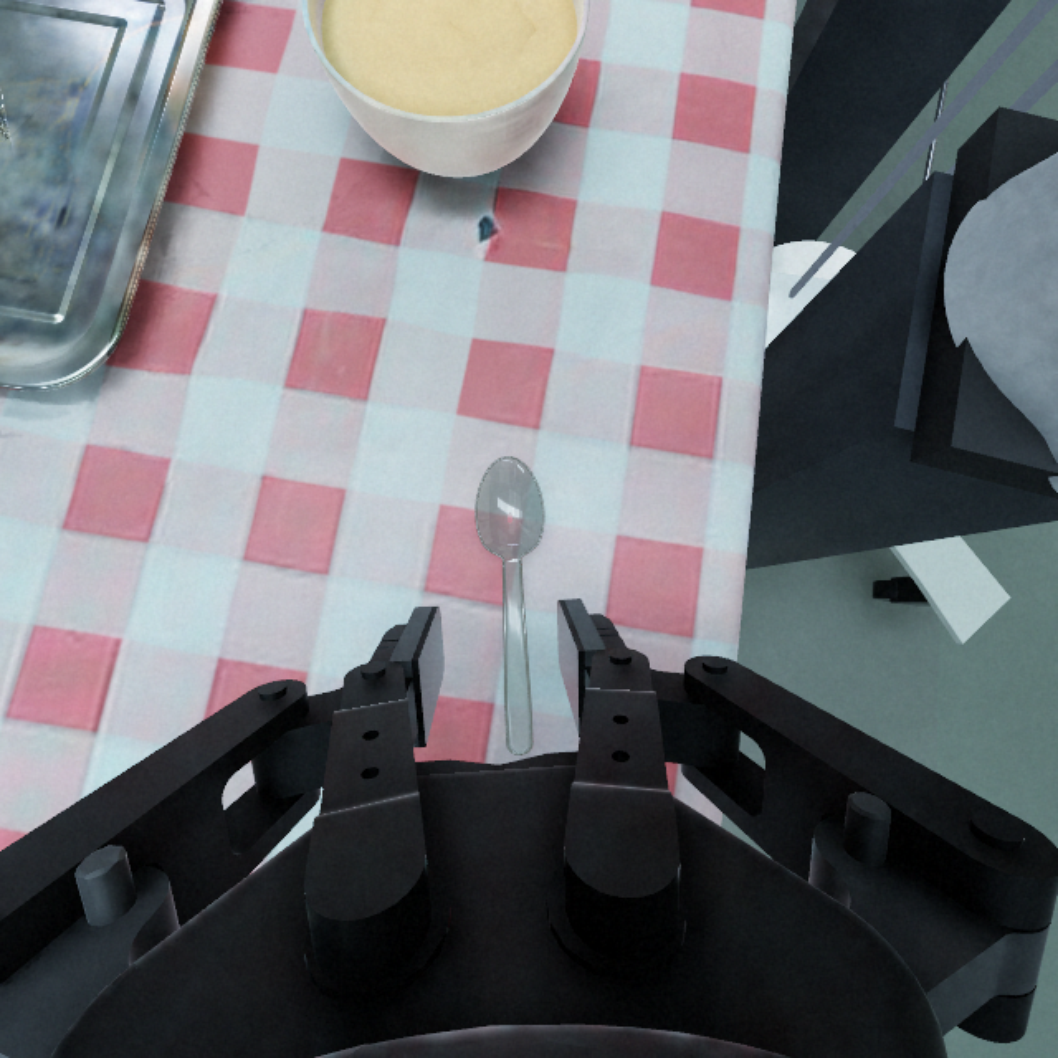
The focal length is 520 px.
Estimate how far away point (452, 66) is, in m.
0.216
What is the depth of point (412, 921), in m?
0.051
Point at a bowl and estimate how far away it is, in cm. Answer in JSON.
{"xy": [500, 128], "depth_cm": 20.9}
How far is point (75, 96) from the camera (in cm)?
25.9
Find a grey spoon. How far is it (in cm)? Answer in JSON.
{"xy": [524, 501], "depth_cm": 23.3}
